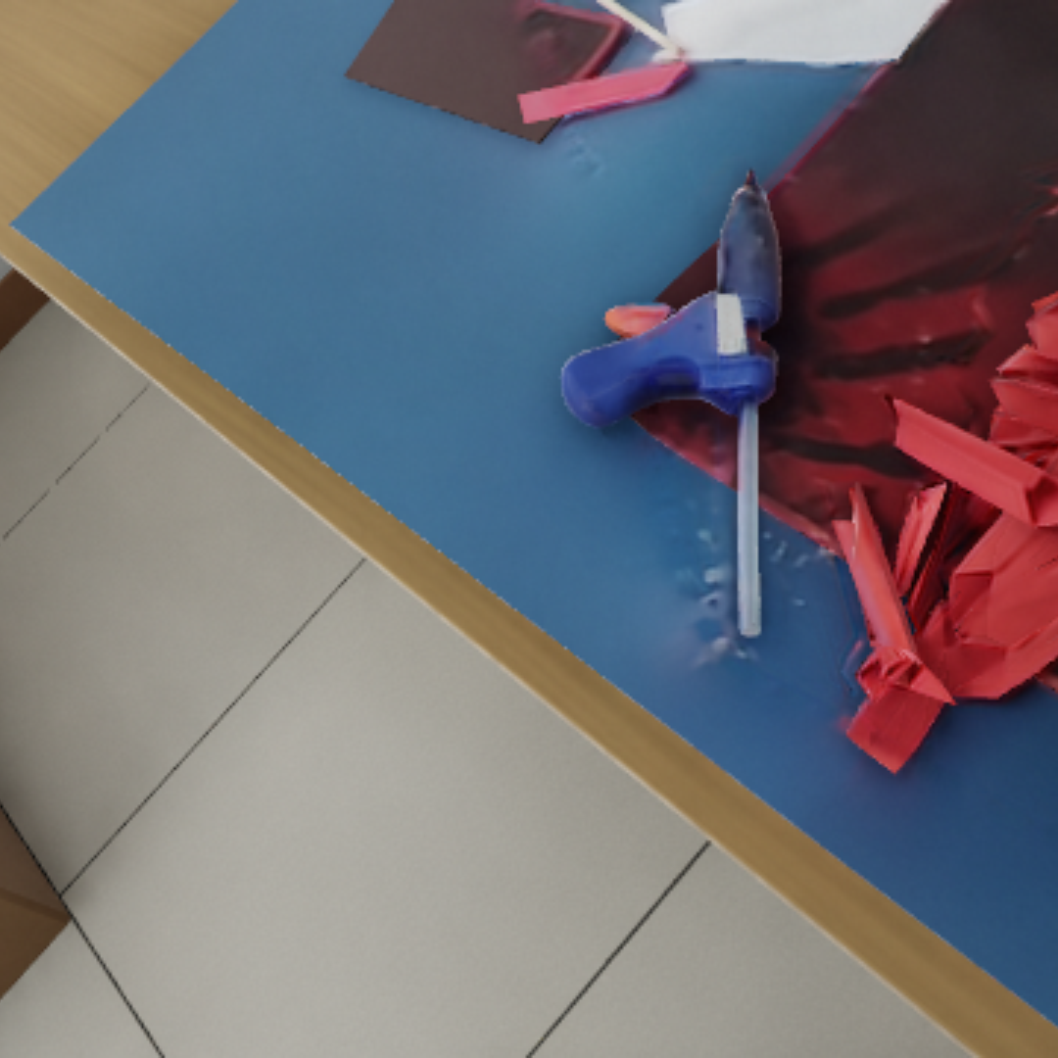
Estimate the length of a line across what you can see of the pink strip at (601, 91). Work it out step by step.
Physical span ≈ 9.4 cm
Endpoints: (523, 109), (684, 73)
Span in the image = sqrt((684 - 523)^2 + (109 - 73)^2) = 165 px
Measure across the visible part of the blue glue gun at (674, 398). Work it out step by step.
Physical span ≈ 8.8 cm
Endpoints: (561, 392), (760, 404)
Span in the image = sqrt((760 - 561)^2 + (404 - 392)^2) = 199 px
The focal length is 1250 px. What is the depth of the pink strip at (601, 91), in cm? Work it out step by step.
Depth = focal length * physical span / span in the image = 1250 * 9.4 / 165 = 71.2 cm
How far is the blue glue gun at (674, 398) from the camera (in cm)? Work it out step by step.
Depth = focal length * physical span / span in the image = 1250 * 8.8 / 199 = 55.3 cm
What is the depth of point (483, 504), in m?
0.57
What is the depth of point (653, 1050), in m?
1.19
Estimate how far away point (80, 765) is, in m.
1.69
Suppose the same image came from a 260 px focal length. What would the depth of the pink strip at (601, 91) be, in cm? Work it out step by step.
Depth = focal length * physical span / span in the image = 260 * 9.4 / 165 = 14.8 cm
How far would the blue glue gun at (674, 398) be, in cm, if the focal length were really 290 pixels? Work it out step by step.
Depth = focal length * physical span / span in the image = 290 * 8.8 / 199 = 12.8 cm
